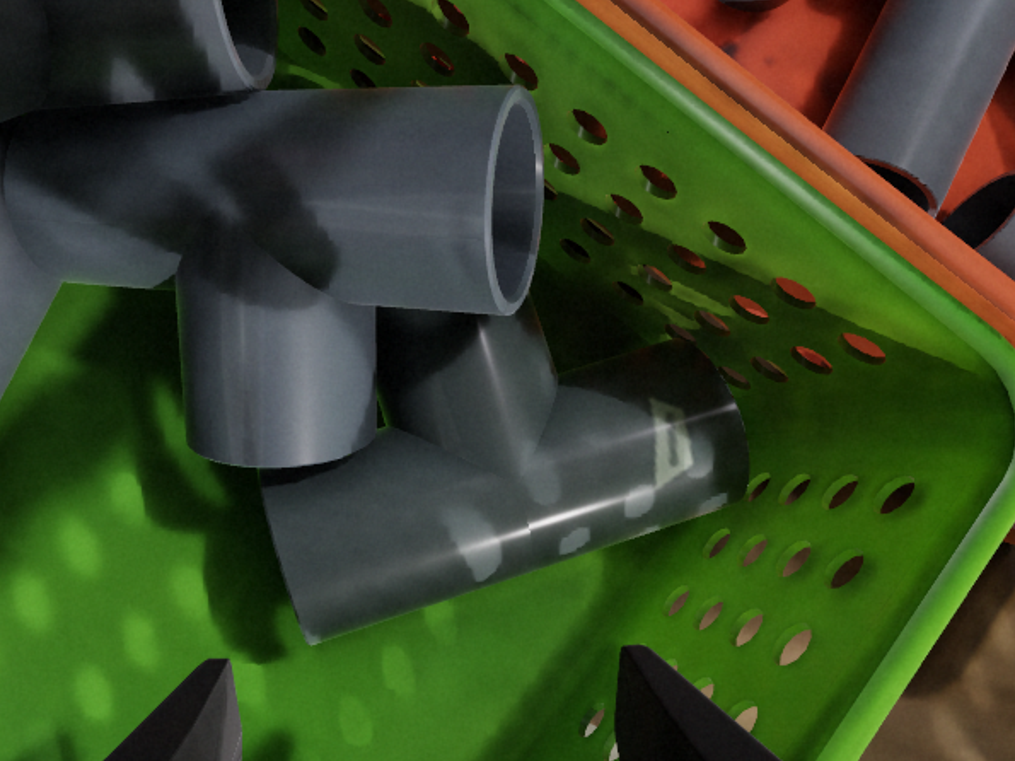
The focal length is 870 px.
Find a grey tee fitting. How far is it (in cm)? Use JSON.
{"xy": [398, 188], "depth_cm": 13.4}
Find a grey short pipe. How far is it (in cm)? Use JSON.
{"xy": [923, 111], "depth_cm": 19.1}
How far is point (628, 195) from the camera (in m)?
0.156
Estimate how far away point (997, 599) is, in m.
0.213
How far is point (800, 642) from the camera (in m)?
0.208
